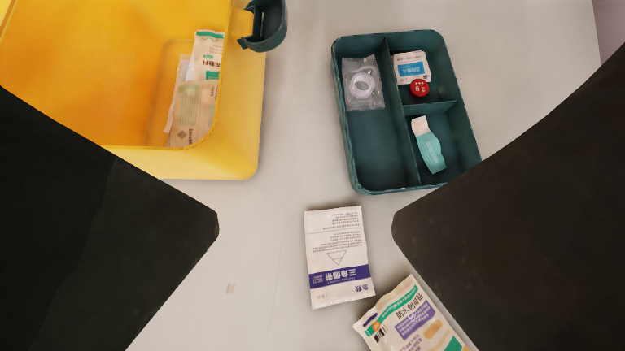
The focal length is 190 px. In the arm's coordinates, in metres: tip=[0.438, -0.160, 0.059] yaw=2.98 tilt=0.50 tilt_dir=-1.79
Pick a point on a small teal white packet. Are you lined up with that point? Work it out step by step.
Small teal white packet: pixel (431, 144)
Where the gripper would land: (306, 211)
Error right in the picture ≈ 0.161 m
Error up in the picture ≈ 0.085 m
Picture right, in the arm's axes = (cos(yaw), sin(yaw)) = (cos(2.98), sin(2.98)) = (-0.987, 0.161)
Picture up, in the arm's axes = (-sin(yaw), cos(yaw)) = (-0.161, -0.987)
Move = error right × picture right + error up × picture up = 0.161 × (-0.987, 0.161) + 0.085 × (-0.161, -0.987) = (-0.173, -0.058) m
New position = tip + move = (0.438, -0.160) + (-0.173, -0.058) = (0.265, -0.218) m
Length of the move = √((-0.173)² + (-0.058)²) = 0.182 m
Lined up (within 0.02 m)? 0.182 ≥ 0.02, so no
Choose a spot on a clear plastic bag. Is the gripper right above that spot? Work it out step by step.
Clear plastic bag: pixel (371, 93)
Where the gripper would land: (306, 211)
Error right in the picture ≈ 0.085 m
Error up in the picture ≈ 0.154 m
Picture right, in the arm's axes = (cos(yaw), sin(yaw)) = (cos(2.98), sin(2.98)) = (-0.987, 0.161)
Picture up, in the arm's axes = (-sin(yaw), cos(yaw)) = (-0.161, -0.987)
Move = error right × picture right + error up × picture up = 0.085 × (-0.987, 0.161) + 0.154 × (-0.161, -0.987) = (-0.109, -0.138) m
New position = tip + move = (0.438, -0.160) + (-0.109, -0.138) = (0.329, -0.298) m
Length of the move = √((-0.109)² + (-0.138)²) = 0.176 m
Lined up (within 0.02 m)? 0.176 ≥ 0.02, so no
